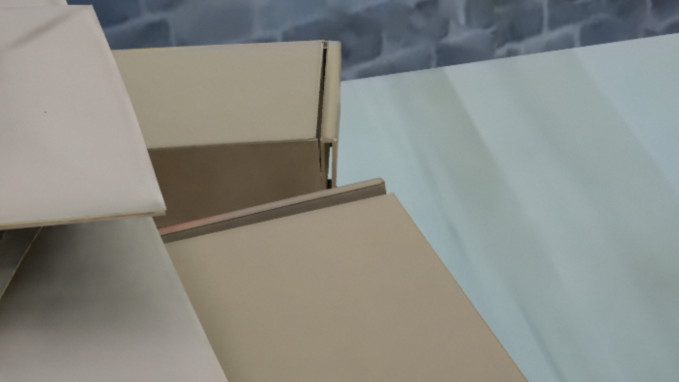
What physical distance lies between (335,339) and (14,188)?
113mm

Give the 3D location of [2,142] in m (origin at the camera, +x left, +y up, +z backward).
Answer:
(0.089, 0.013, -0.419)

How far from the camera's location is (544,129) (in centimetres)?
89.2

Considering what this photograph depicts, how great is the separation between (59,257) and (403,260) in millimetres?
114

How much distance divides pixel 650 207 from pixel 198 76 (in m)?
0.251

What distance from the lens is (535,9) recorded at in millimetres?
1559

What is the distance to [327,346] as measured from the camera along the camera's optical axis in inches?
18.34

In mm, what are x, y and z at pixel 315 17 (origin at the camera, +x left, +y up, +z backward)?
(21, 157, -1437)

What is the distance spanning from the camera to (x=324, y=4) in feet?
4.711

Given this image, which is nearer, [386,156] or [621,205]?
[621,205]

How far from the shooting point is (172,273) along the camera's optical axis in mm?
446

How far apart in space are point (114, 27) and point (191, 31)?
0.238ft

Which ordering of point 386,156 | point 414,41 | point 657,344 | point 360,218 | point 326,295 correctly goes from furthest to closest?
point 414,41 > point 386,156 > point 657,344 > point 360,218 > point 326,295

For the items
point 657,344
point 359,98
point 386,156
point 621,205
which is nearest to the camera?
point 657,344

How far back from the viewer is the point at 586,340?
2.363 feet

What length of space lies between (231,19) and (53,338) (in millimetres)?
1001

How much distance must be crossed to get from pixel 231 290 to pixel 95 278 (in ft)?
0.217

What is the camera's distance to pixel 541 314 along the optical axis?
2.427 ft

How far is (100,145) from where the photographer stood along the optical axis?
42.1cm

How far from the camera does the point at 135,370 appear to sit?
1.330 feet

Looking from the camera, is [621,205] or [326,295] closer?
[326,295]

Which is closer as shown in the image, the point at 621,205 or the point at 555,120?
the point at 621,205

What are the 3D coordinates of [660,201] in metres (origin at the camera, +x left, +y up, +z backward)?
(-0.164, -0.005, -0.818)
